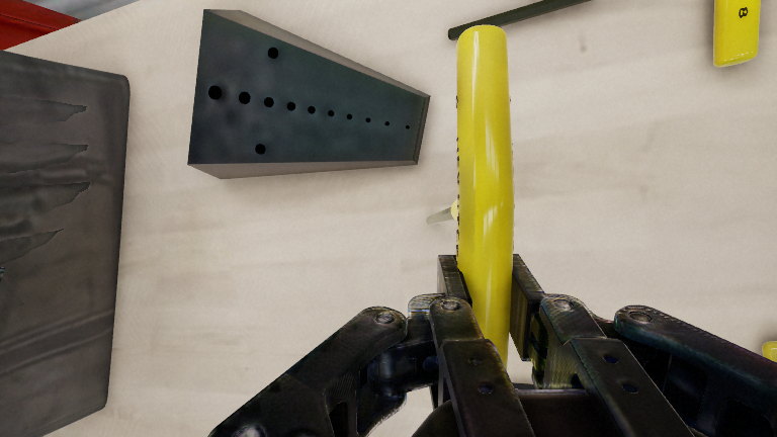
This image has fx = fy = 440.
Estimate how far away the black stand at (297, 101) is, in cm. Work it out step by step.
Real size ≈ 19.5 cm
Endpoints: (195, 90), (426, 115)
Size in pixels = √((426 - 195)² + (115 - 90)²) = 232 px
Distance from the camera = focal length × real size / size in pixels = 440 × 19.5 / 232 = 37.0 cm
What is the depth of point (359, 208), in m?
0.379
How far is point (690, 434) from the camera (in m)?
0.074
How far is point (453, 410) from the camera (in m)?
0.087
